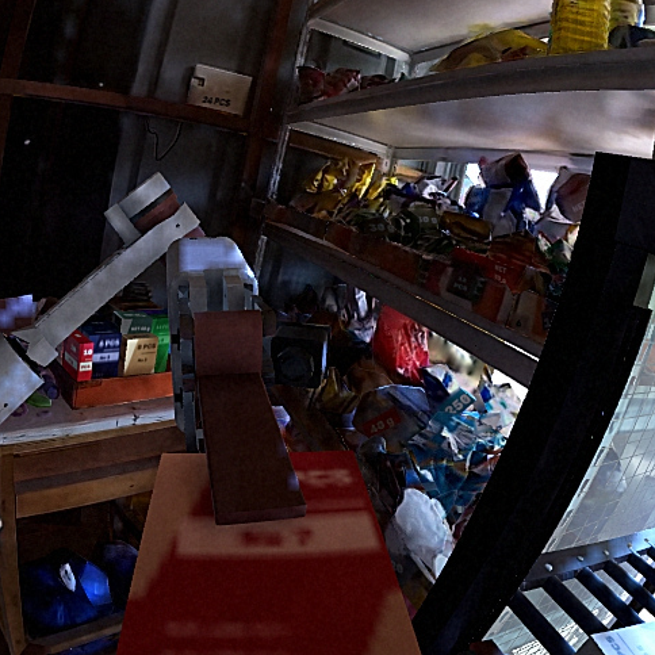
Query: how far is it the yellow oil bottle at pixel <573, 34> to the spot at <397, 593>
Measure in metres. Use a full sentence.
Result: A straight line from the yellow oil bottle at pixel <573, 34> to the spot at <397, 593> would be 0.638 metres long.
Query: What depth does the camera see the red box at pixel <221, 623> at? Measure in metres. Use a full sentence.
Result: Relative to the camera, the red box at pixel <221, 623> sits at a depth of 0.077 metres.
Query: Depth reading at the cardboard box at pixel <228, 87>? Measure in metres. Use a full sentence.
Result: The cardboard box at pixel <228, 87> appears at a camera distance of 1.306 metres.
Query: How far into the scene is the teal snack packet at pixel <422, 447>, counting from the camera? Measure in metres. Use a full sentence.
Result: Seen from the camera, the teal snack packet at pixel <422, 447> lies at a depth of 0.715 metres.
Query: Which one's further back, the spot at <320, 646> or the shelving rack at pixel <605, 110>? Use a full sentence.
Result: Comparing the spot at <320, 646> with the shelving rack at pixel <605, 110>, the object at greater depth is the shelving rack at pixel <605, 110>.
Query: the yellow oil bottle at pixel <573, 34> or the spot at <598, 129> nearer to camera
Use a full sentence.
Result: Weighing the yellow oil bottle at pixel <573, 34> against the spot at <598, 129> for camera distance, the nearer is the yellow oil bottle at pixel <573, 34>.
Query: What's the additional depth of the spot at <215, 94> compared with the spot at <475, 452>? Measure in metres. Use a full sentence.
Result: The depth offset of the spot at <215, 94> relative to the spot at <475, 452> is 0.625 metres.
